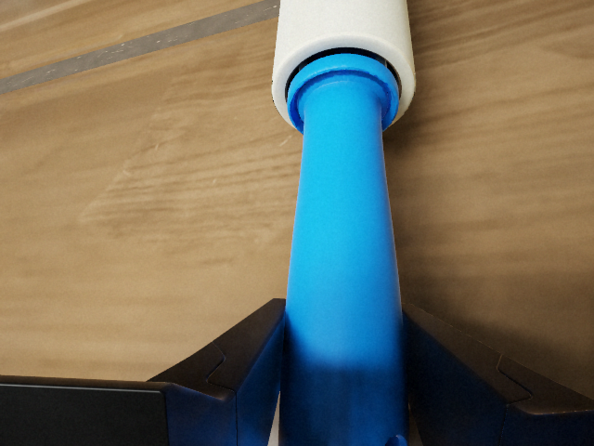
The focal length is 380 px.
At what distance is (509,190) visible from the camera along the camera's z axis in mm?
145

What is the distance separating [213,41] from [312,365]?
0.779 ft

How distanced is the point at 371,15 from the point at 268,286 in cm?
10.6

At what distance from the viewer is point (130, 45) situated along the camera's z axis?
0.942 ft

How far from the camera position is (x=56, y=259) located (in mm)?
211

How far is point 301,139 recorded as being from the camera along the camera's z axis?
0.191m

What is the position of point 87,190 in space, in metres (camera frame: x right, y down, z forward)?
(-0.126, -0.019, 0.229)

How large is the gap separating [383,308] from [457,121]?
113 mm

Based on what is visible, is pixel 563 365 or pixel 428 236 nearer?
pixel 563 365

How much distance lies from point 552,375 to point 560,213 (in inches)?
2.21

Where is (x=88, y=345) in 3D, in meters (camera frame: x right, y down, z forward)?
(-0.097, 0.057, 0.178)

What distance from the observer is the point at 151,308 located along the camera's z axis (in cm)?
17.6

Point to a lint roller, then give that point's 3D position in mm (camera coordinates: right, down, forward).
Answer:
(329, 366), at (7, 30, 81)

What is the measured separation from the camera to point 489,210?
0.144 metres

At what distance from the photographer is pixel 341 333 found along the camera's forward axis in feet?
0.274

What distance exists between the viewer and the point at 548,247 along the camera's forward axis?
0.433ft

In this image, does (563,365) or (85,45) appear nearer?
(563,365)

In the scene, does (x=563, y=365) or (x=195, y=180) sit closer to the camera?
(x=563, y=365)
